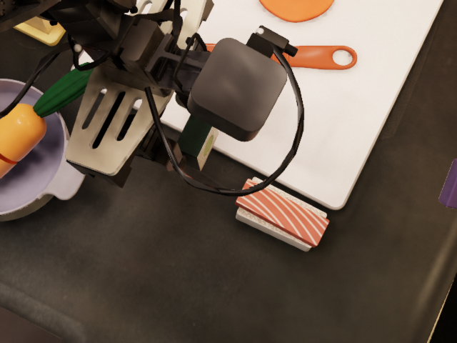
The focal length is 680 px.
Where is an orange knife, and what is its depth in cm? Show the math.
Pixel: (316, 53)
Edges: (320, 45), (320, 69)
Size in the image = 69 - 45 = 24 px
Actual size ≈ 2.3 cm
Depth = focal length · actual size / size in the image = 680 · 2.3 / 24 = 65.2 cm
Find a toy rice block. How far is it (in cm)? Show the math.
Pixel: (243, 214)
Edges: (236, 212), (309, 248)
Size in the image = √((309 - 236)² + (248 - 212)²) = 81 px
Actual size ≈ 6.9 cm
Depth = focal length · actual size / size in the image = 680 · 6.9 / 81 = 57.9 cm
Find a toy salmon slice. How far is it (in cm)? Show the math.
Pixel: (304, 226)
Edges: (274, 226), (289, 199)
Size in the image = √((289 - 274)² + (226 - 199)²) = 31 px
Actual size ≈ 2.6 cm
Depth = focal length · actual size / size in the image = 680 · 2.6 / 31 = 57.0 cm
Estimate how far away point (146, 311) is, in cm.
57.3
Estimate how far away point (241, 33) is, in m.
0.642
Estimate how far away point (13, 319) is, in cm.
53.0
